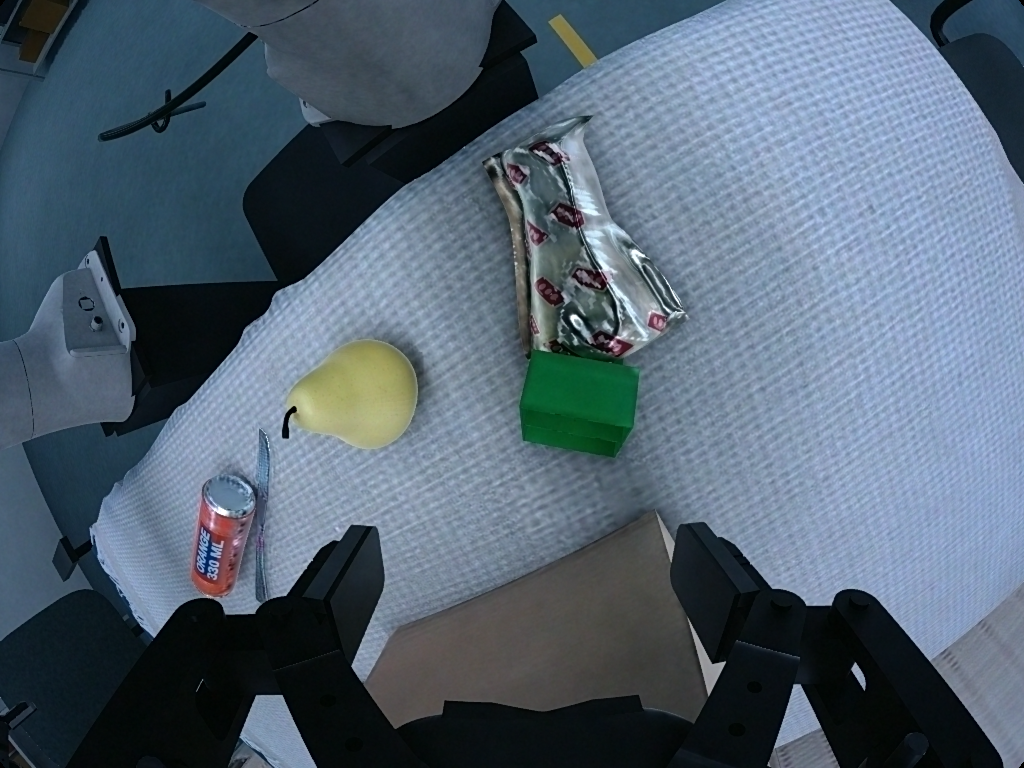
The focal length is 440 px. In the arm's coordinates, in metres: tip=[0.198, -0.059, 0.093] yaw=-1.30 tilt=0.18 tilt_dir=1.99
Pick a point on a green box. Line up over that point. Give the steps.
Green box: pixel (569, 411)
Where the gripper would land: (563, 410)
Offset right in the picture ≈ 0.005 m
Offset up in the picture ≈ 0.008 m
Picture right, in the arm's axes = (cos(yaw), sin(yaw)) = (cos(-1.30), sin(-1.30)) = (0.267, -0.964)
Picture up, in the arm's axes = (-sin(yaw), cos(yaw)) = (0.964, 0.267)
Move = offset right · picture right + offset up · picture up = 0.005 · (0.267, -0.964) + 0.008 · (0.964, 0.267) = (0.009, -0.003) m
Target = tip + move = (0.198, -0.059) + (0.009, -0.003) = (0.207, -0.062) m
Length of the move = √(0.009² + (-0.003)²) = 0.009 m
Lined up to begin with (within 0.02 m)? 0.009 < 0.02, so yes
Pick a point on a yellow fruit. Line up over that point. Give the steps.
Yellow fruit: pixel (367, 397)
Where the gripper would land: (563, 410)
Offset right in the picture ≈ -0.113 m
Offset up in the picture ≈ 0.011 m
Picture right, in the arm's axes = (cos(yaw), sin(yaw)) = (cos(-1.30), sin(-1.30)) = (0.267, -0.964)
Picture up, in the arm's axes = (-sin(yaw), cos(yaw)) = (0.964, 0.267)
Move = offset right · picture right + offset up · picture up = -0.113 · (0.267, -0.964) + 0.011 · (0.964, 0.267) = (-0.020, 0.112) m
Target = tip + move = (0.198, -0.059) + (-0.020, 0.112) = (0.178, 0.053) m
Length of the move = √((-0.020)² + 0.112²) = 0.114 m
Lined up to begin with (within 0.02 m)? 0.114 ≥ 0.02, so no
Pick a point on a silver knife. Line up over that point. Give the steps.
Silver knife: pixel (264, 473)
Where the gripper would land: (563, 410)
Offset right in the picture ≈ -0.274 m
Offset up in the picture ≈ -0.086 m
Picture right, in the arm's axes = (cos(yaw), sin(yaw)) = (cos(-1.30), sin(-1.30)) = (0.267, -0.964)
Picture up, in the arm's axes = (-sin(yaw), cos(yaw)) = (0.964, 0.267)
Move = offset right · picture right + offset up · picture up = -0.274 · (0.267, -0.964) + (-0.086) · (0.964, 0.267) = (-0.156, 0.241) m
Target = tip + move = (0.198, -0.059) + (-0.156, 0.241) = (0.042, 0.182) m
Length of the move = √((-0.156)² + 0.241²) = 0.287 m
Lined up to begin with (within 0.02 m)? 0.287 ≥ 0.02, so no
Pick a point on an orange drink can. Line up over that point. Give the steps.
Orange drink can: pixel (214, 522)
Where the gripper would land: (563, 410)
Offset right in the picture ≈ -0.304 m
Offset up in the picture ≈ -0.118 m
Picture right, in the arm's axes = (cos(yaw), sin(yaw)) = (cos(-1.30), sin(-1.30)) = (0.267, -0.964)
Picture up, in the arm's axes = (-sin(yaw), cos(yaw)) = (0.964, 0.267)
Move = offset right · picture right + offset up · picture up = -0.304 · (0.267, -0.964) + (-0.118) · (0.964, 0.267) = (-0.195, 0.262) m
Target = tip + move = (0.198, -0.059) + (-0.195, 0.262) = (0.003, 0.203) m
Length of the move = √((-0.195)² + 0.262²) = 0.327 m
Lined up to begin with (within 0.02 m)? 0.327 ≥ 0.02, so no
